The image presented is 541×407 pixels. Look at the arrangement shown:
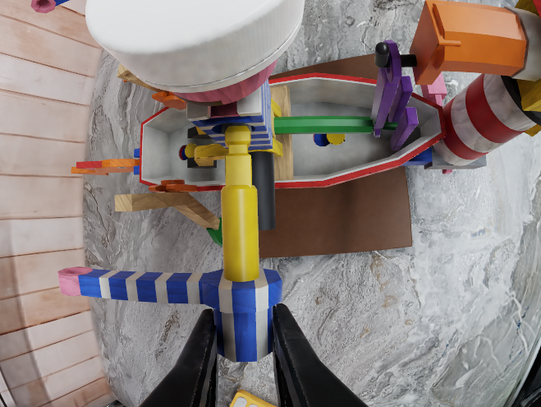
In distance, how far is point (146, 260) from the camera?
33.7 centimetres

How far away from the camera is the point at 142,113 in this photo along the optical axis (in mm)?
335

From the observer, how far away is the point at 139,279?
77mm

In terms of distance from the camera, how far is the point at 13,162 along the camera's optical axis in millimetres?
284

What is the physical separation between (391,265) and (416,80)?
0.205m

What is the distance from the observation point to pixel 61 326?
1.181 feet

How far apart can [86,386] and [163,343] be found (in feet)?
1.085

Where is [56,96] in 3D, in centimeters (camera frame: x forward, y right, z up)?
(34.3, -40.0, 20.2)

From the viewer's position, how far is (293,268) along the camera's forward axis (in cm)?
26.5

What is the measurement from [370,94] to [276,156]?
6.9 cm

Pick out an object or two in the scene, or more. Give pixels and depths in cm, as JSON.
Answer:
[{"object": "orange block", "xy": [456, 26], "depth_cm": 3.7}]

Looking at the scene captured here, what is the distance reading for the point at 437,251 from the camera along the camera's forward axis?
0.215 metres

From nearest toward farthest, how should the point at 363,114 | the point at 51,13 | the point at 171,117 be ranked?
the point at 363,114 → the point at 171,117 → the point at 51,13

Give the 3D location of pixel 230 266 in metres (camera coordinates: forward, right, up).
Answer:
(0.081, -0.013, -0.020)

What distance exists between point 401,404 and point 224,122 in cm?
34.7

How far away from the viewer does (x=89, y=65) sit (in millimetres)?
395

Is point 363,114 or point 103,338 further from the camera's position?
point 103,338

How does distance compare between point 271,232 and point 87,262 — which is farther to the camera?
point 87,262
